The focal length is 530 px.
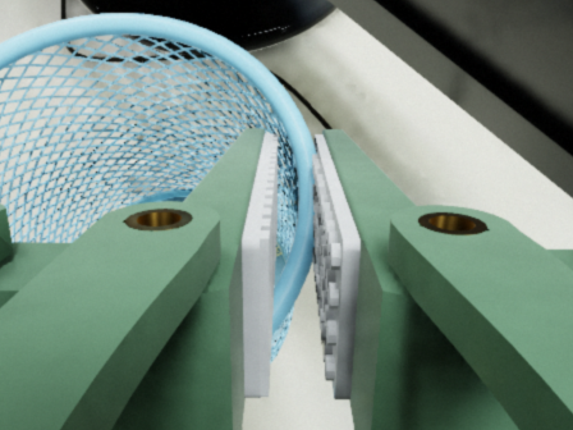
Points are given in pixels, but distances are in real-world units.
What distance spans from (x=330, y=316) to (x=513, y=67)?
0.153 metres

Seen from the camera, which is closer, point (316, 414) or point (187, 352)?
point (187, 352)

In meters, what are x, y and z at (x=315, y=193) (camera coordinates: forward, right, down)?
(0.101, 0.006, -0.004)

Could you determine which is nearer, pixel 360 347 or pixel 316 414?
pixel 360 347

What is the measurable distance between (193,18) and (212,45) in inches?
8.49

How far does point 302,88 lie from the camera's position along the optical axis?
31.6 cm

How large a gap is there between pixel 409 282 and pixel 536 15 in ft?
0.506

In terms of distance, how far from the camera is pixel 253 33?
315 millimetres

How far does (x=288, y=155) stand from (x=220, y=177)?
5.0 cm

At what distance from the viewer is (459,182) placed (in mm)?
295

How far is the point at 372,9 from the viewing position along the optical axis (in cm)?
21.4

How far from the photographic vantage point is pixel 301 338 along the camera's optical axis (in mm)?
264

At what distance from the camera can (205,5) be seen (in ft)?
1.047

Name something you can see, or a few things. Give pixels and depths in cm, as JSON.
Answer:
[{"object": "blue mesh container", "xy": [27, 42], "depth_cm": 12.0}]

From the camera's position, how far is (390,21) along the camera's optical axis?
21.1 cm

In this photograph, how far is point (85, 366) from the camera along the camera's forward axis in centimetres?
2.7

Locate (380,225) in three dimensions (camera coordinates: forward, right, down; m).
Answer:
(0.061, 0.011, 0.001)
